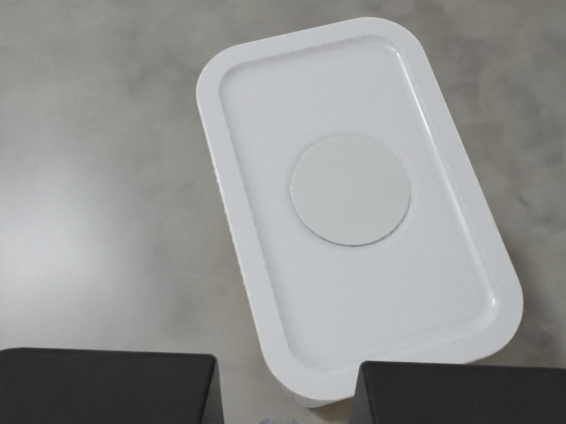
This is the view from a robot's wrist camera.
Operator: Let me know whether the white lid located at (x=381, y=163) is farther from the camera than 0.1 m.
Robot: Yes.
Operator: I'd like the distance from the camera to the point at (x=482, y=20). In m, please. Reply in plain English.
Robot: I'd say 0.486 m.
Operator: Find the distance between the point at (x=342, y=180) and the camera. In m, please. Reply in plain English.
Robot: Around 0.264 m.
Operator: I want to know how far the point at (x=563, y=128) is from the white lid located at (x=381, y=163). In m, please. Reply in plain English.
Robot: Straight line: 0.250 m.
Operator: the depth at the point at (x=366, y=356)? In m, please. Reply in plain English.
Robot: Around 0.239 m.
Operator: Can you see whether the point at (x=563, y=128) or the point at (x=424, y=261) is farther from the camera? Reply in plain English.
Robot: The farther one is the point at (x=563, y=128).
